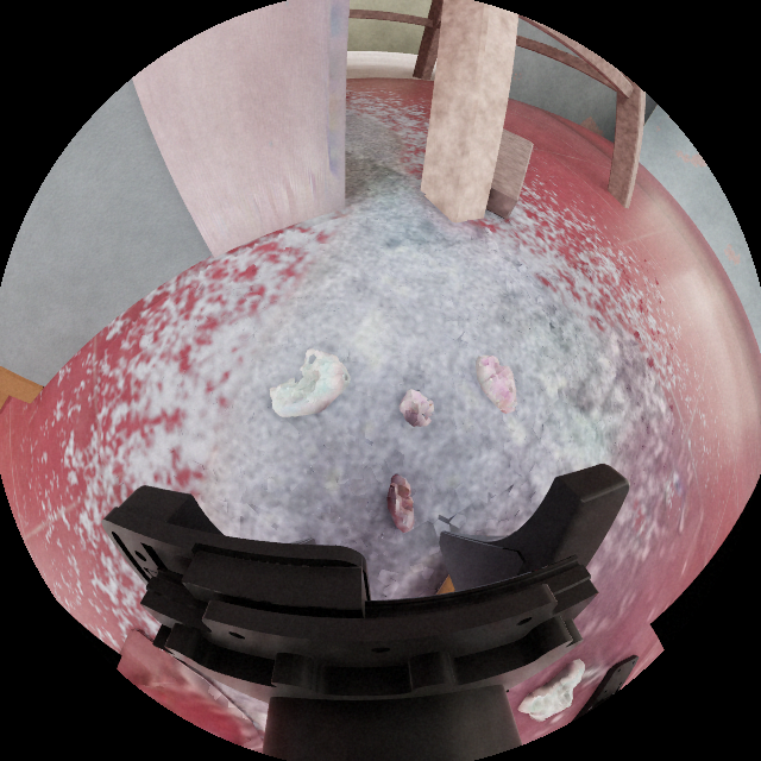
forward gap from the fingertips along the gripper's axis to the pale wooden plank at pixel <465, 159> - 6 inches
the spot at pixel <421, 392> offset from the fingertips along pointing direction - 3 inches
fingertip centering move for the pale wooden plank at pixel <465, 159> - 4 inches right; 12 inches up
TCP-closest the spot at pixel <139, 360> or the spot at pixel <348, 272> - The spot at pixel <348, 272>
lateral and vertical fingertip move to the spot at pixel <421, 392> - 1 inch right; 3 inches up
